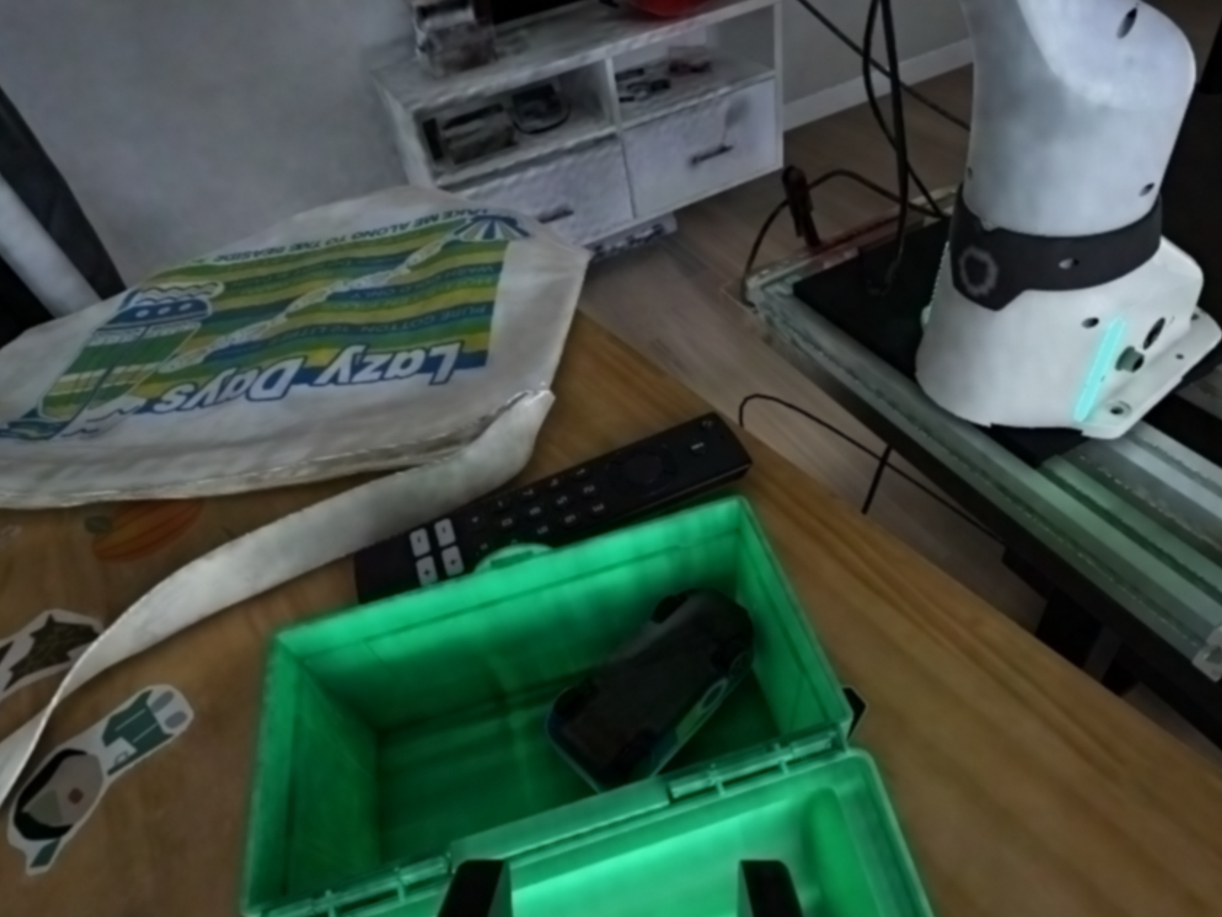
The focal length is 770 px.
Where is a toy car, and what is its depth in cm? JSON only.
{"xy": [622, 749], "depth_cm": 20.7}
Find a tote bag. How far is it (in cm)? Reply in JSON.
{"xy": [384, 314], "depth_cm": 43.6}
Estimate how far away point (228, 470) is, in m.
0.347
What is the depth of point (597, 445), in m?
0.339
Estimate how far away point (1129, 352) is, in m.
0.515
